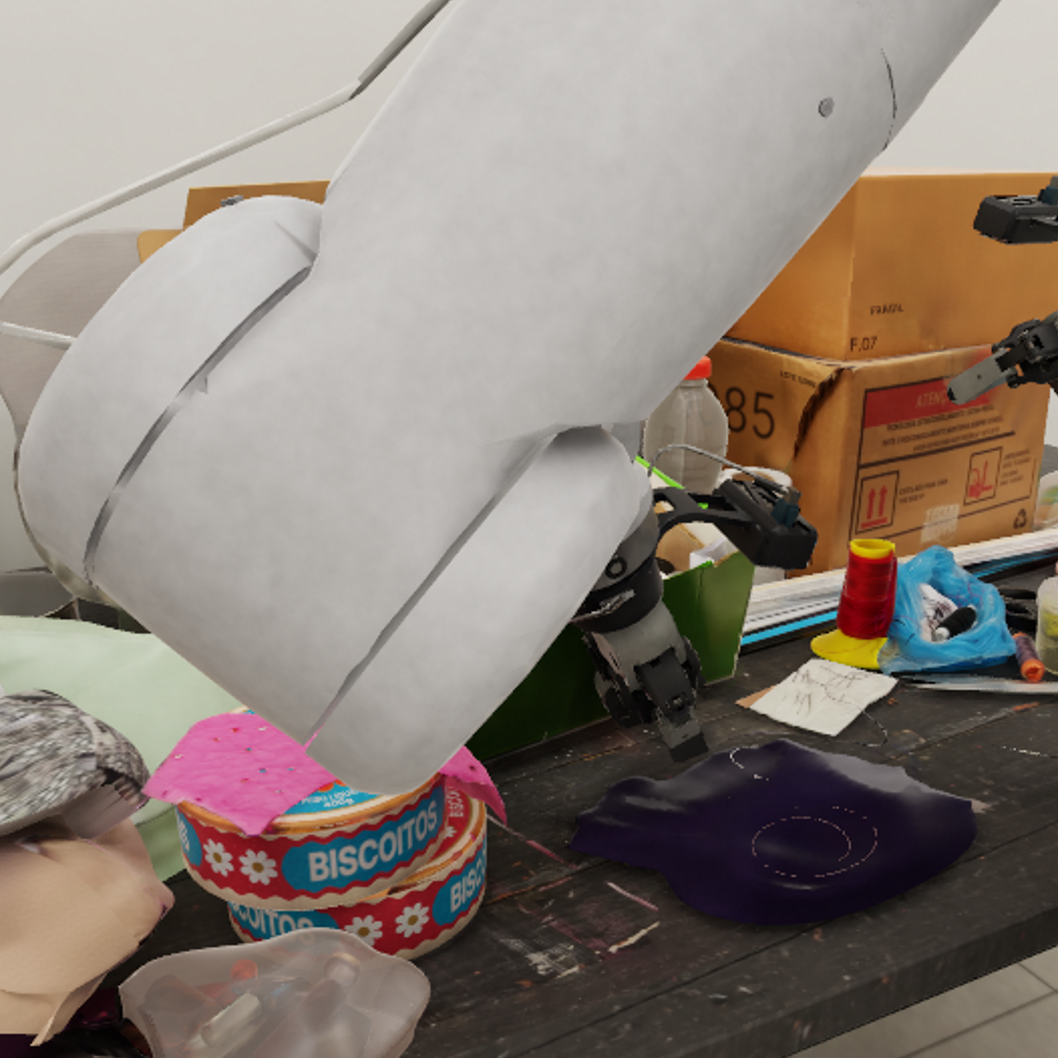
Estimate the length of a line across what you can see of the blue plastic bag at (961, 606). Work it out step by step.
True span ≈ 9.0 cm
Edges: (895, 611), (1005, 604)
Span in pixels = √((1005 - 895)² + (611 - 604)²) = 110 px
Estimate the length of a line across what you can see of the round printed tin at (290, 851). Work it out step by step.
True span ≈ 12.3 cm
Edges: (185, 864), (446, 834)
Span in pixels = √((446 - 185)² + (864 - 834)²) = 263 px
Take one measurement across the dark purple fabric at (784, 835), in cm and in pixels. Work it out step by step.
True span ≈ 19.6 cm
Edges: (605, 791), (936, 874)
Span in pixels = √((936 - 605)² + (874 - 791)²) = 341 px
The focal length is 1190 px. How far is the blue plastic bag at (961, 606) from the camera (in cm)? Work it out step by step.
Distance = focal length × true span / span in pixels = 1190 × 9.0 / 110 = 97.4 cm
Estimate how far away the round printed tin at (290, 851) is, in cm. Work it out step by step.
Distance = focal length × true span / span in pixels = 1190 × 12.3 / 263 = 55.7 cm
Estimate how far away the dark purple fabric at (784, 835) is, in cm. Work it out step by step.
Distance = focal length × true span / span in pixels = 1190 × 19.6 / 341 = 68.4 cm
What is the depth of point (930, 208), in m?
0.997
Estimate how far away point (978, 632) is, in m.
0.908
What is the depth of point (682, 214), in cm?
22.9
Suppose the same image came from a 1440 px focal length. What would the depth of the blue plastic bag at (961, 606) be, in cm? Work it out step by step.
Distance = focal length × true span / span in pixels = 1440 × 9.0 / 110 = 117.8 cm
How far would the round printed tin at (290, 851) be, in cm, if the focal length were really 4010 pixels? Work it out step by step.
Distance = focal length × true span / span in pixels = 4010 × 12.3 / 263 = 187.5 cm
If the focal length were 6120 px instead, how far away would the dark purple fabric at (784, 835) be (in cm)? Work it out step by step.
Distance = focal length × true span / span in pixels = 6120 × 19.6 / 341 = 351.8 cm
